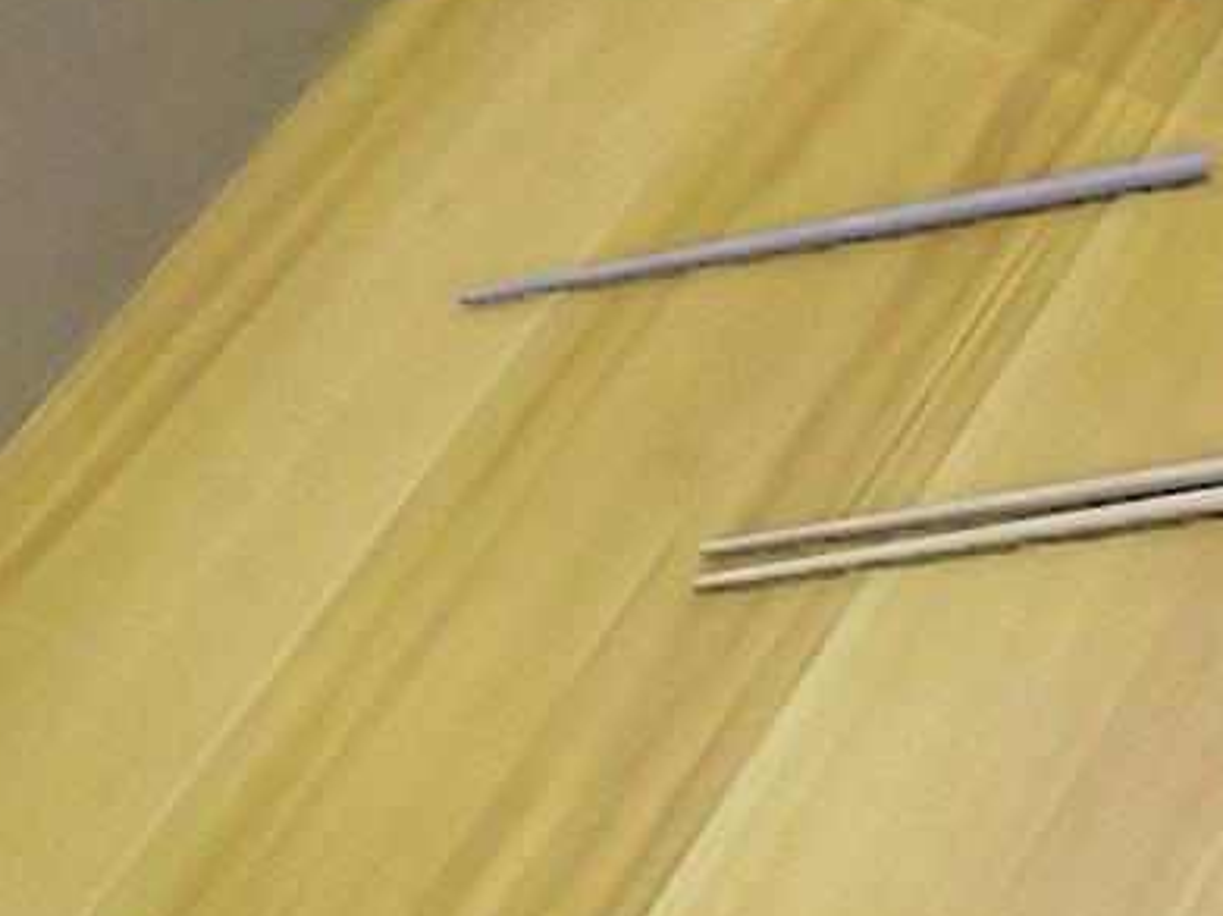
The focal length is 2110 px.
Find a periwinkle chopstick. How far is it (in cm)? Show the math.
Position in the image: (841, 230)
Edges: (457, 298), (1209, 161)
Span in the image = √((1209 − 457)² + (298 − 161)²) = 764 px
Physical span ≈ 24.9 cm
Depth = focal length × physical span / span in the image = 2110 × 24.9 / 764 = 68.8 cm
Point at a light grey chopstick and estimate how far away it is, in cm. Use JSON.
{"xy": [785, 569], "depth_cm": 63.4}
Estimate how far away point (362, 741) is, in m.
0.633
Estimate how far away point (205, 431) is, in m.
0.697
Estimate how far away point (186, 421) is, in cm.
70.0
